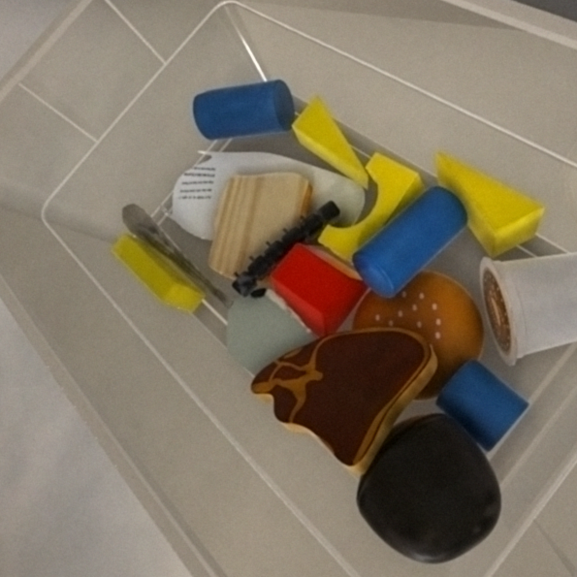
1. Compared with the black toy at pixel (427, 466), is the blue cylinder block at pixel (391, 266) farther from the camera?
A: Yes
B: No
A
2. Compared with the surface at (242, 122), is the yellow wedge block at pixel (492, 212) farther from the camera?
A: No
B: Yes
A
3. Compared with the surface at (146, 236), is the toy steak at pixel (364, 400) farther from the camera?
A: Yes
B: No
B
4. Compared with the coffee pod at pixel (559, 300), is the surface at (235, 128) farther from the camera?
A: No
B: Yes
B
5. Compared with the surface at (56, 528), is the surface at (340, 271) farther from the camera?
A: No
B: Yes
A
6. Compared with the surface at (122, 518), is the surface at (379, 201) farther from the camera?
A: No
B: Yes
A
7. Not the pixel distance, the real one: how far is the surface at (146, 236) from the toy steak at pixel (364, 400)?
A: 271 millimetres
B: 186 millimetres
B
